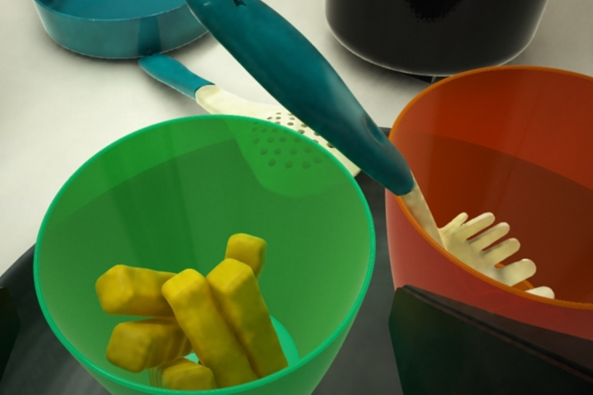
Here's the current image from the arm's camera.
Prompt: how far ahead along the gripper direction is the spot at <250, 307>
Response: 3.0 cm

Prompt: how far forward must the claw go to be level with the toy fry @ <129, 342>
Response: 1.6 cm

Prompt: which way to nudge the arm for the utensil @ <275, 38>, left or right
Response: right

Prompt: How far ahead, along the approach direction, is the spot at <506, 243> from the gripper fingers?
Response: 6.8 cm

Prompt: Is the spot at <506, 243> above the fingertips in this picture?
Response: yes

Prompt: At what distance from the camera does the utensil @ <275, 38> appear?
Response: 10.6 cm

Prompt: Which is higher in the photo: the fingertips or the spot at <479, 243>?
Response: the spot at <479, 243>

